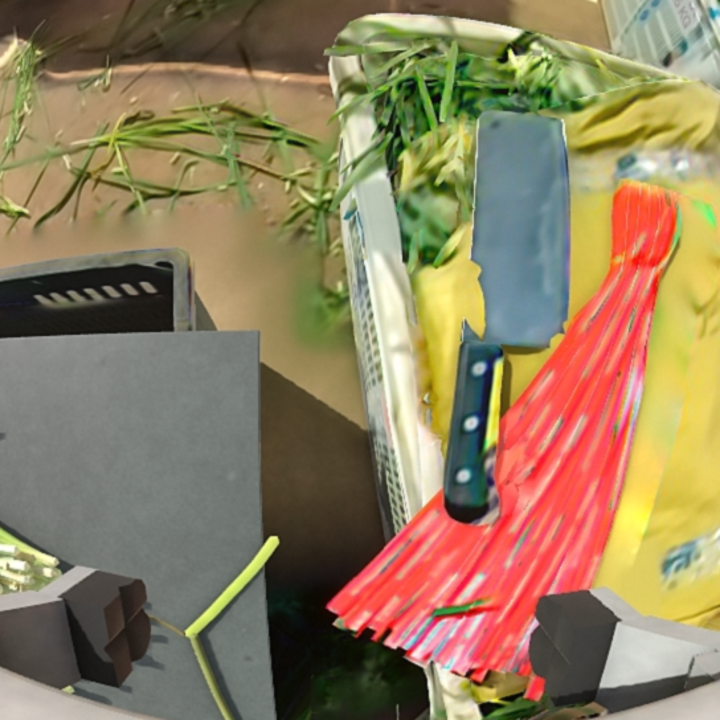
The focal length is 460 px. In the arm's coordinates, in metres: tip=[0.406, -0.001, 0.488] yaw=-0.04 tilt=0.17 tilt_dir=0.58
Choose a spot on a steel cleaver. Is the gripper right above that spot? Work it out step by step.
Steel cleaver: at (528, 199)
Going straight down, the gripper lands at: (295, 449)
Offset right in the image ≈ 0.137 m
Offset up in the image ≈ 0.193 m
Image right, in the arm's axes = (cos(yaw), sin(yaw)) = (cos(-0.04), sin(-0.04)) = (0.999, -0.040)
Image up, in the arm's axes = (-sin(yaw), cos(yaw)) = (0.040, 0.999)
Move = offset right × image right + offset up × image up = 0.137 × (0.999, -0.040) + 0.193 × (0.040, 0.999) = (0.145, 0.187) m
Target = tip + move = (0.406, -0.001) + (0.145, 0.187) = (0.551, 0.186) m
Length of the move = √(0.145² + 0.187²) = 0.237 m
Lined up (within 0.02 m)? 0.237 ≥ 0.02, so no
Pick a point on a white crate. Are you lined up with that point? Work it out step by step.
White crate: at (379, 298)
Going straight down, the gripper lands at: (295, 449)
Offset right in the image ≈ 0.042 m
Offset up in the image ≈ 0.120 m
Image right, in the arm's axes = (cos(yaw), sin(yaw)) = (cos(-0.04), sin(-0.04)) = (0.999, -0.040)
Image up, in the arm's axes = (-sin(yaw), cos(yaw)) = (0.040, 0.999)
Move = offset right × image right + offset up × image up = 0.042 × (0.999, -0.040) + 0.120 × (0.040, 0.999) = (0.047, 0.118) m
Target = tip + move = (0.406, -0.001) + (0.047, 0.118) = (0.453, 0.117) m
Length of the move = √(0.047² + 0.118²) = 0.127 m
Lined up (within 0.02 m)? 0.127 ≥ 0.02, so no
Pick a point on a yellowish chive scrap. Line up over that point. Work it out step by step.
Yellowish chive scrap: at (221, 604)
Going straight down, the gripper lands at: (295, 449)
Offset right in the image ≈ -0.055 m
Offset up in the image ≈ -0.096 m
Image right, in the arm's axes = (cos(yaw), sin(yaw)) = (cos(-0.04), sin(-0.04)) = (0.999, -0.040)
Image up, in the arm's axes = (-sin(yaw), cos(yaw)) = (0.040, 0.999)
Move = offset right × image right + offset up × image up = -0.055 × (0.999, -0.040) + (-0.096) × (0.040, 0.999) = (-0.059, -0.094) m
Target = tip + move = (0.406, -0.001) + (-0.059, -0.094) = (0.347, -0.095) m
Length of the move = √((-0.059)² + (-0.094)²) = 0.111 m
Lined up to begin with (within 0.02 m)? 0.111 ≥ 0.02, so no
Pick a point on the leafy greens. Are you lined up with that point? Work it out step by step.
Leafy greens: at (437, 115)
Going straight down, the gripper lands at: (295, 449)
Offset right in the image ≈ 0.080 m
Offset up in the image ≈ 0.262 m
Image right, in the arm's axes = (cos(yaw), sin(yaw)) = (cos(-0.04), sin(-0.04)) = (0.999, -0.040)
Image up, in the arm's axes = (-sin(yaw), cos(yaw)) = (0.040, 0.999)
Move = offset right × image right + offset up × image up = 0.080 × (0.999, -0.040) + 0.262 × (0.040, 0.999) = (0.090, 0.259) m
Target = tip + move = (0.406, -0.001) + (0.090, 0.259) = (0.496, 0.258) m
Length of the move = √(0.090² + 0.259²) = 0.274 m
Lined up (within 0.02 m)? 0.274 ≥ 0.02, so no
